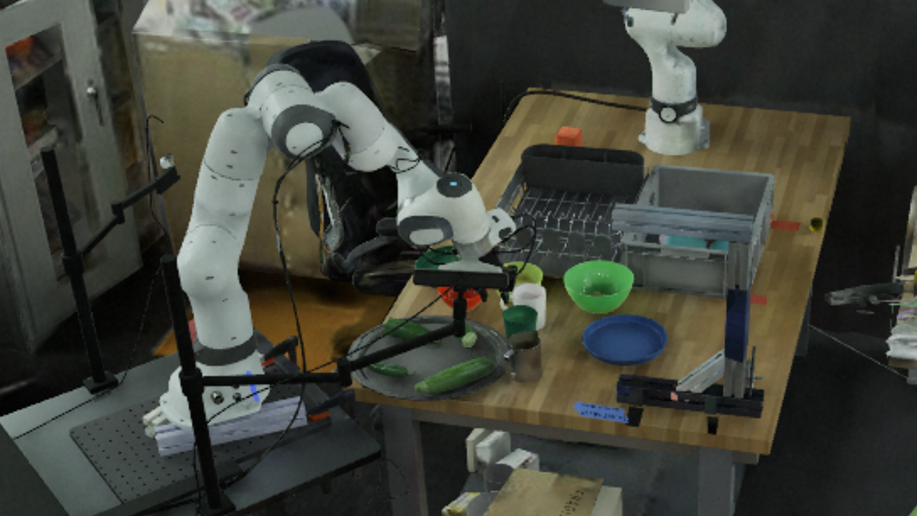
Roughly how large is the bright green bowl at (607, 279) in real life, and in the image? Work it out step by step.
Physical size ≈ 14.8 cm
Opposite edges: (566, 286), (632, 286)
Size in the image = 632 - 566 = 66 px
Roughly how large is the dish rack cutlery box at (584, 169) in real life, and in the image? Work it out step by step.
Physical size ≈ 29.9 cm
Opposite edges: (522, 164), (643, 174)
Size in the image = √((643 - 522)² + (174 - 164)²) = 121 px
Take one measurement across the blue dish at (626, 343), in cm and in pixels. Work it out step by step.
Physical size ≈ 18.5 cm
Opposite edges: (581, 339), (667, 339)
Size in the image = 667 - 581 = 86 px
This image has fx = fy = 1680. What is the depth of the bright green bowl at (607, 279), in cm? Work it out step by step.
Distance from the camera = focal length · physical size / size in the image = 1680 · 14.8 / 66 = 376.7 cm
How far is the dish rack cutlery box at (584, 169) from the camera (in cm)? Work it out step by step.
Distance from the camera = focal length · physical size / size in the image = 1680 · 29.9 / 121 = 415.1 cm
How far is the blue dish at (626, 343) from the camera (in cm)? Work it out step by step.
Distance from the camera = focal length · physical size / size in the image = 1680 · 18.5 / 86 = 361.4 cm
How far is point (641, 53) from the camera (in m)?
4.654
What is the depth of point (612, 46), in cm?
466.0
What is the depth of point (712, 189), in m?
4.076
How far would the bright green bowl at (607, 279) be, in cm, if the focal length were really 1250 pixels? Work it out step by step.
Distance from the camera = focal length · physical size / size in the image = 1250 · 14.8 / 66 = 280.3 cm
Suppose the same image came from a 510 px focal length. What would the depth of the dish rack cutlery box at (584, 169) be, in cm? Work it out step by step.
Distance from the camera = focal length · physical size / size in the image = 510 · 29.9 / 121 = 126.0 cm
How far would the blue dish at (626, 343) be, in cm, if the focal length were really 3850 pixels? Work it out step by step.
Distance from the camera = focal length · physical size / size in the image = 3850 · 18.5 / 86 = 828.2 cm
